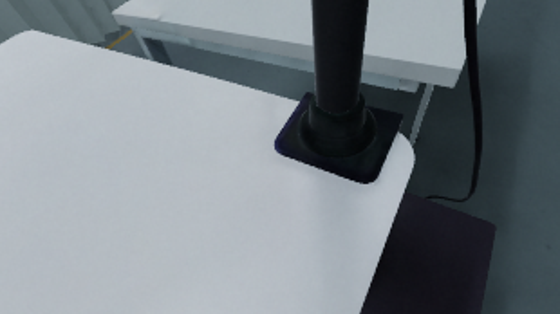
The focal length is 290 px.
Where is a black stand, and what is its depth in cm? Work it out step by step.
Location: (333, 150)
Edge pixels: (293, 112), (388, 152)
Apparent size = sqrt((388 - 293)**2 + (152 - 112)**2) = 103 px
Physical size ~ 7.5 cm
Distance = focal length * physical size / apparent size = 290 * 7.5 / 103 = 21.1 cm
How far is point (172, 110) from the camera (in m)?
0.270
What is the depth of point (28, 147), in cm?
27.9
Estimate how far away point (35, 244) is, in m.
0.206
